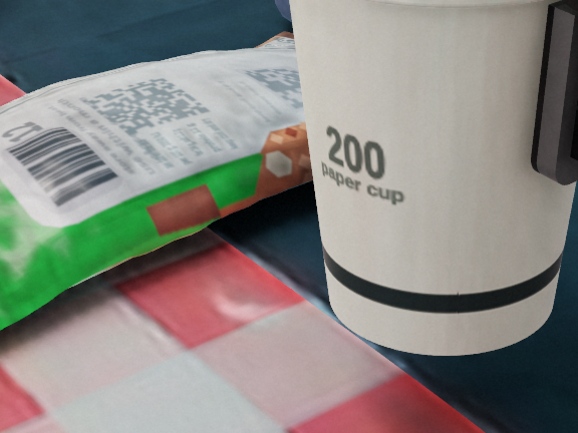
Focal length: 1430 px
- depth from camera for the spot at pixel (x=446, y=35)
In cm, please. Tell me briefly.
- I'd estimate 26.9 cm.
- Looking at this photo, is the spot at pixel (x=552, y=199) or the spot at pixel (x=409, y=403) farther from where the picture was taken? Tell me briefly.
- Farther: the spot at pixel (x=409, y=403)
- How far is the spot at pixel (x=291, y=36) from me, looking through this camera (cm)? Tell me briefly.
- Around 52.1 cm.
- From the camera, how far is the spot at pixel (x=425, y=184) (cm)? Tell me briefly.
- The spot at pixel (x=425, y=184) sits about 28.8 cm away.
- How far is it from the spot at pixel (x=409, y=403) over to the spot at pixel (x=552, y=199) (cm)? Tell me briefly.
- Close to 7.7 cm.
- Looking at this photo, what's the depth of the spot at pixel (x=314, y=359) (cm)? Tell me briefly.
- The depth is 36.9 cm.
- What's the z-distance of the spot at pixel (x=7, y=7) from the camera (cm)? Tell me briefly.
- It's 57.9 cm away.
